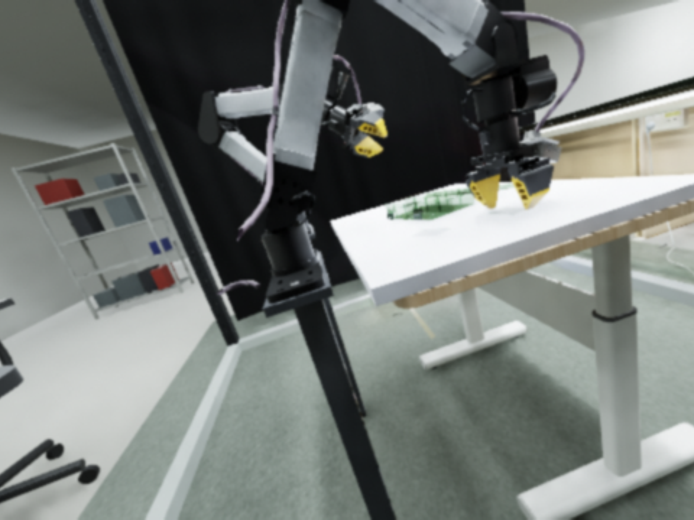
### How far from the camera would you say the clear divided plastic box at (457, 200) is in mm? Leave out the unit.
645

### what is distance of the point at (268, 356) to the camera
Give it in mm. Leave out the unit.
1663

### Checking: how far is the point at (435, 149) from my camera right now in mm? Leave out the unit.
1936

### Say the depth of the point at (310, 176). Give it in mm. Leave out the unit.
398

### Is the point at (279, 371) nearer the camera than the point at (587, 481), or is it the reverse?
point at (587, 481)

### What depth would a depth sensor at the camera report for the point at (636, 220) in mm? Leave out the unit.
386

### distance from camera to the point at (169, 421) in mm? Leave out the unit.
1363

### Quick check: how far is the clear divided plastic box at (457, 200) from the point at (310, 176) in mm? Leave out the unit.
378

